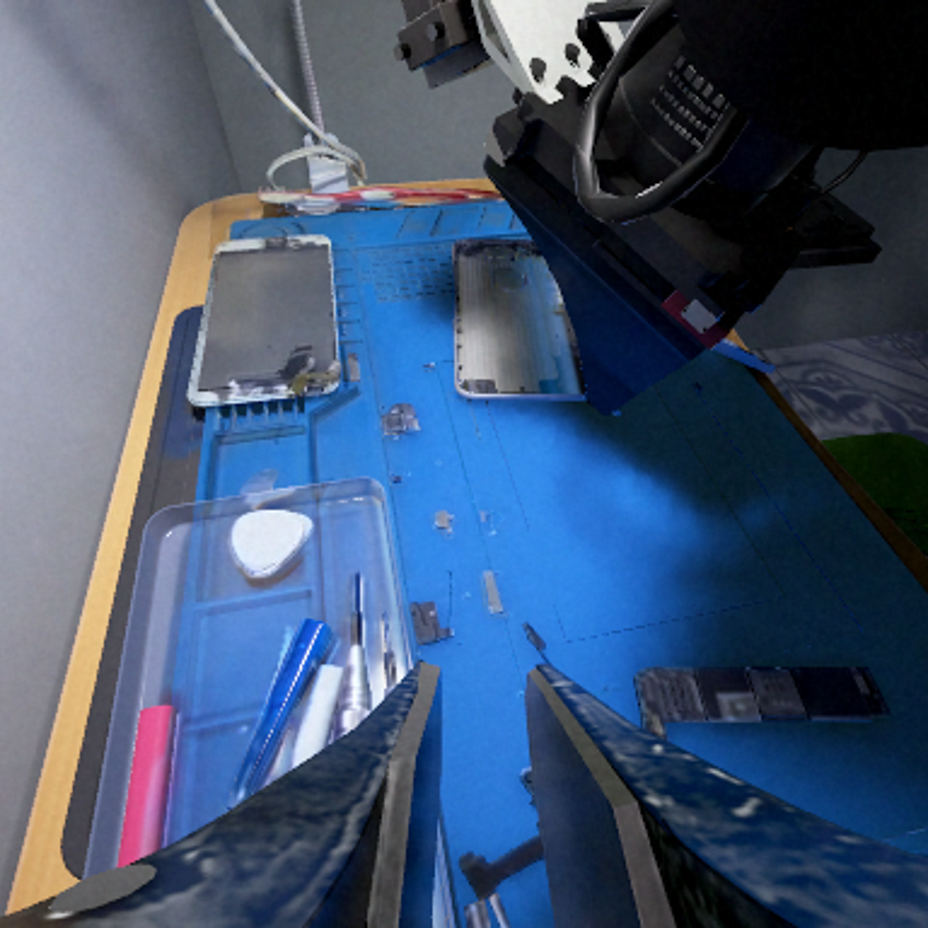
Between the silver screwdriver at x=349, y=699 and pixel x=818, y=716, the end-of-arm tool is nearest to the silver screwdriver at x=349, y=699.
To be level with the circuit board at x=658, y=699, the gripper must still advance 48 mm.
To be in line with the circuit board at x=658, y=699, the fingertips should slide 68 mm right.
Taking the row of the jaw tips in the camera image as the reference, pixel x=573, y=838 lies below it.
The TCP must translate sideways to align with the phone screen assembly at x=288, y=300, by 104 mm left.
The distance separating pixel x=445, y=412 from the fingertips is 186 mm.
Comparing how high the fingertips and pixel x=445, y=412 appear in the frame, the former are lower.
